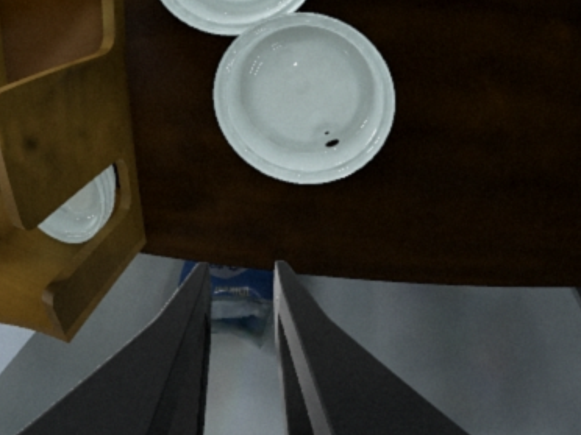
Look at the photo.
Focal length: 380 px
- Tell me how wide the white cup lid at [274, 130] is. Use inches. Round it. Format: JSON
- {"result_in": 4}
